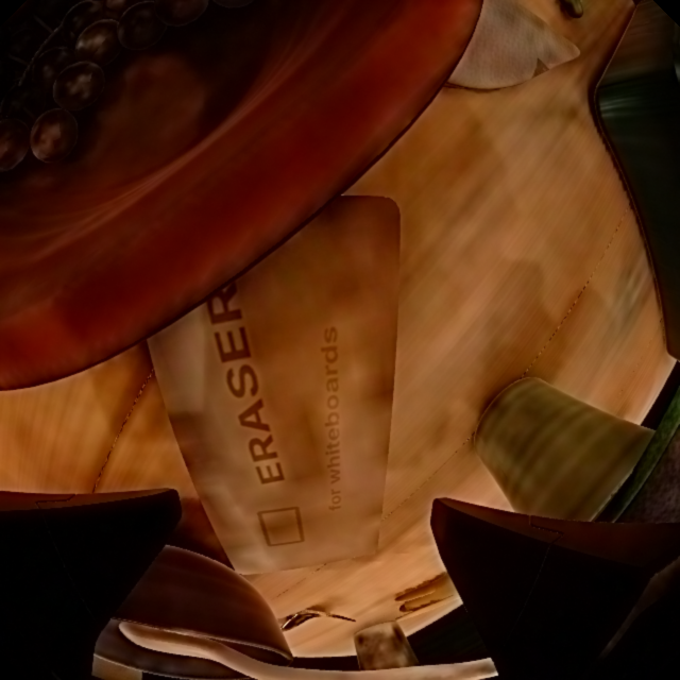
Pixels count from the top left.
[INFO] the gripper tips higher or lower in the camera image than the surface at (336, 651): higher
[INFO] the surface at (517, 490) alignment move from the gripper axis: 91 mm right, 16 mm down
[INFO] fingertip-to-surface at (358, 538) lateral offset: 19 mm right
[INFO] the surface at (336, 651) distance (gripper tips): 422 mm
